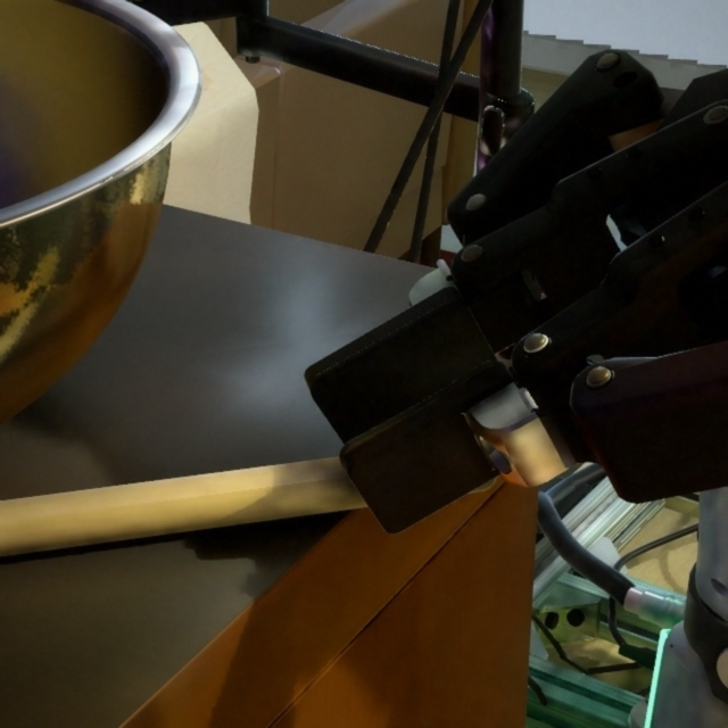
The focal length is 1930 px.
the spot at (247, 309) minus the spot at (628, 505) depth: -104 centimetres
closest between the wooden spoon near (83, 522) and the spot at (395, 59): The wooden spoon near (83, 522)
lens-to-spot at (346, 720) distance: 42 centimetres
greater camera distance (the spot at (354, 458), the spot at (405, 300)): The spot at (405, 300)
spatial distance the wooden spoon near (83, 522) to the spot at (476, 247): 10 centimetres
